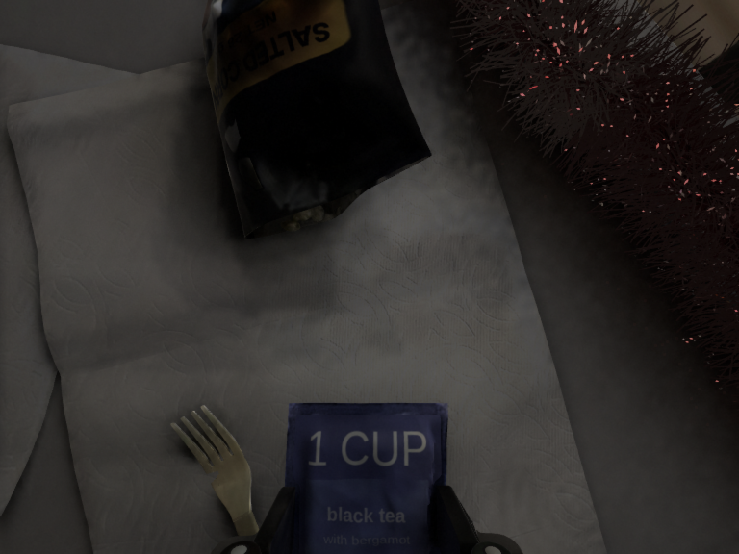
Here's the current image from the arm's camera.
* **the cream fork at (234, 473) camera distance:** 19.2cm
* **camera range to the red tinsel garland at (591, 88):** 19.5cm
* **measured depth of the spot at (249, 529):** 18.0cm
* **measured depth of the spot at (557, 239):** 20.9cm
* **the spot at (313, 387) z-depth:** 19.6cm
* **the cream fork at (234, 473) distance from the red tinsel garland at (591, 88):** 30.0cm
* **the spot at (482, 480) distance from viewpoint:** 19.2cm
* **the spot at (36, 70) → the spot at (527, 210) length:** 32.6cm
